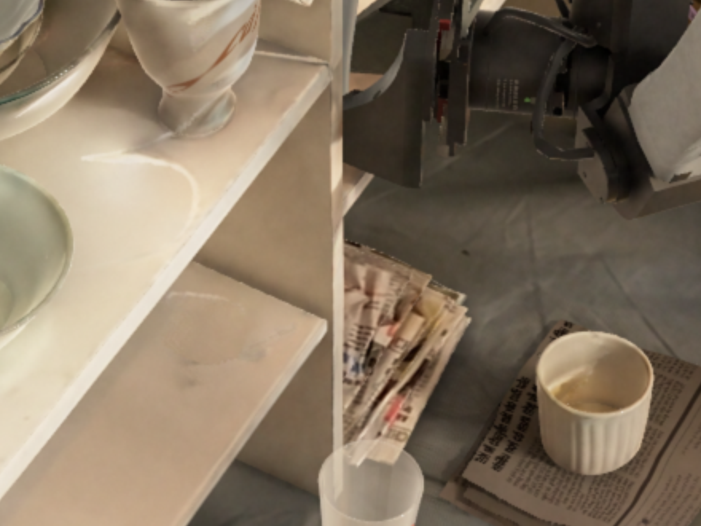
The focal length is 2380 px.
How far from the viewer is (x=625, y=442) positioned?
1.547 m

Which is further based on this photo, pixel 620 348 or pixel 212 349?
pixel 620 348

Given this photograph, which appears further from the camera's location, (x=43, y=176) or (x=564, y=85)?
(x=564, y=85)

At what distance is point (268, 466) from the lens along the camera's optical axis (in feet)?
5.162

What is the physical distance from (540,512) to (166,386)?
296 millimetres

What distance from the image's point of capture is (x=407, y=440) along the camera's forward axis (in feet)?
5.212

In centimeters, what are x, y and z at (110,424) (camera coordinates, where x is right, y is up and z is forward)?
(-13.7, -9.3, 136.6)

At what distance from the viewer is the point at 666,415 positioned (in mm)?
1607

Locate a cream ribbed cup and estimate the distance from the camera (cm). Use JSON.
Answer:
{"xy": [614, 381], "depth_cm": 158.9}

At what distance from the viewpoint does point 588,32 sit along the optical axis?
130.4cm

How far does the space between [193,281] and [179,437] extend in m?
0.116

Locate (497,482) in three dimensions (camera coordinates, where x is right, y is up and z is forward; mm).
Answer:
(97, -144, 1562)

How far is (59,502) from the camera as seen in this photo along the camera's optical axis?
4.367 feet

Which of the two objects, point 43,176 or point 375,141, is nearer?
point 43,176

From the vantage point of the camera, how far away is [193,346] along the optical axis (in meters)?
1.403

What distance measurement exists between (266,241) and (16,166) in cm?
22.4

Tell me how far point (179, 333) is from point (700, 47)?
0.388 metres

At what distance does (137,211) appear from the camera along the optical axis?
3.931 feet

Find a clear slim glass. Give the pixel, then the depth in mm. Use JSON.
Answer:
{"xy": [384, 515], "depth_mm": 1456}
